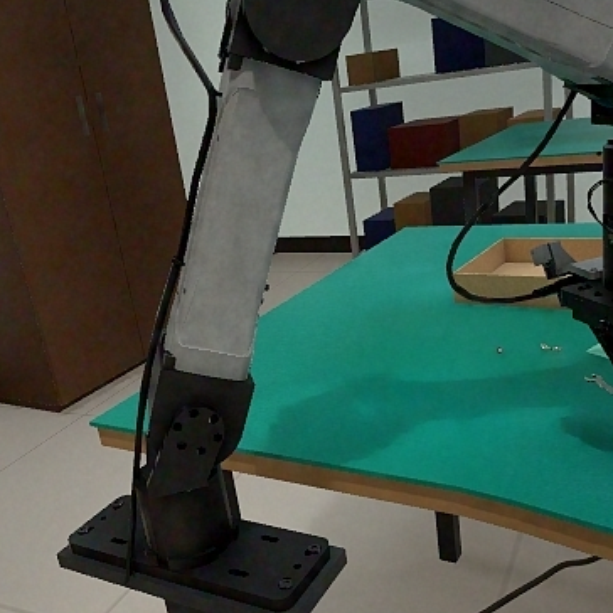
Input: Work out how far the surface at (378, 495) is from the camera's viewpoint. A rough figure will do.
Output: 0.64 m
Input: Work out how far the surface at (549, 536) is from the camera's viewpoint. A rough figure will do.
Output: 0.56 m
Input: Work out how far the surface at (310, 539) is from the camera's viewpoint. A rough figure will do.
Output: 0.52 m
Input: Work out how far the surface at (266, 527) is from the camera's viewpoint. A rough figure will do.
Output: 0.54 m
